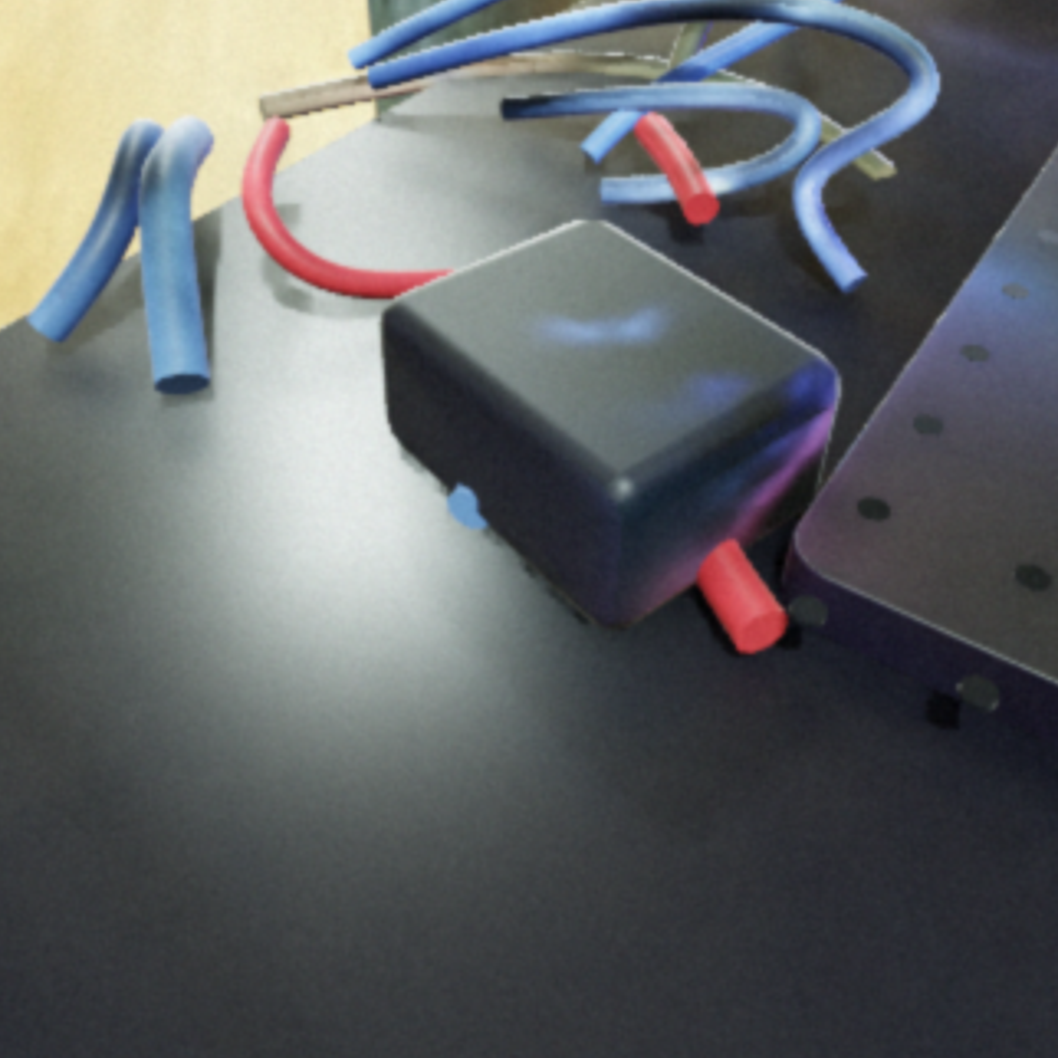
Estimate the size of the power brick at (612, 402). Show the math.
Physical span ~ 6.6 cm
Edges: (465, 266), (760, 538)
Span in the image = sqrt((760 - 465)**2 + (538 - 266)**2) = 401 px
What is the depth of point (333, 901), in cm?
14.4
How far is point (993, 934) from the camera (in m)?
0.14
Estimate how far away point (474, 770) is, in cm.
15.9
